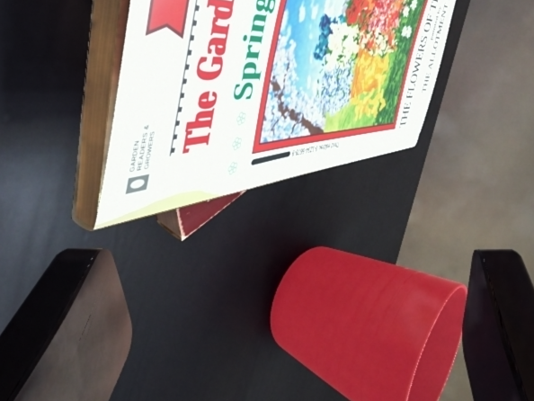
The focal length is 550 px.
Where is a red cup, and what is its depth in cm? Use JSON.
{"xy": [343, 317], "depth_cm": 25.6}
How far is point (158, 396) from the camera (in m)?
0.226
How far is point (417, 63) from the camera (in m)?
0.265
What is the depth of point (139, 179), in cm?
13.8
